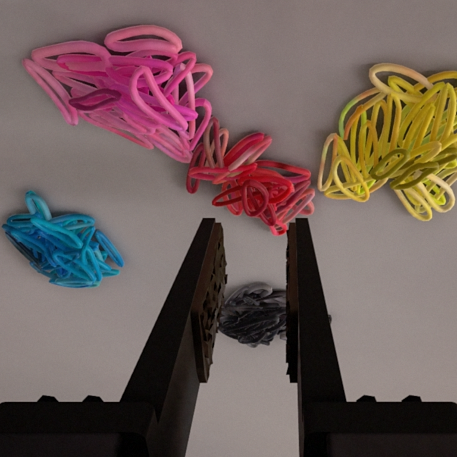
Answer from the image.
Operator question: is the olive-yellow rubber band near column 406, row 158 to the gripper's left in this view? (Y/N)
N

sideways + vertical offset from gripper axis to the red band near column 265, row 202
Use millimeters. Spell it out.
two millimetres to the right / four millimetres up

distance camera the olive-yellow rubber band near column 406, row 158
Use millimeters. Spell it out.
one hundred fifty-three millimetres

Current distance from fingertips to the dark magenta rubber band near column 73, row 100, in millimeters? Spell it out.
eighty-one millimetres

